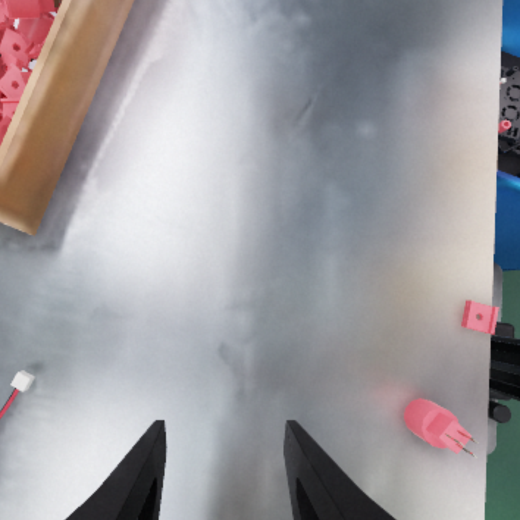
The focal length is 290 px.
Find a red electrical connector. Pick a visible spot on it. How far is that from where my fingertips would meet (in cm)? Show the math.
Where the fingertips would meet: at (225, 434), depth ≈ 9.5 cm
Red electrical connector: at (445, 426), depth ≈ 12.3 cm
Ahead = object depth − fingertip depth = 12.3 − 9.5 = 2.8 cm
Right of the fingertips ≈ 9.4 cm
Down from the fingertips ≈ 1.2 cm
Distance = √(ahead² + right² + down²) = √(2.8² + 9.4² + 1.2²) = 9.9 cm
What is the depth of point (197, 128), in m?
0.158
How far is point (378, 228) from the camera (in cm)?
15.2
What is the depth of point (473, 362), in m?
0.146
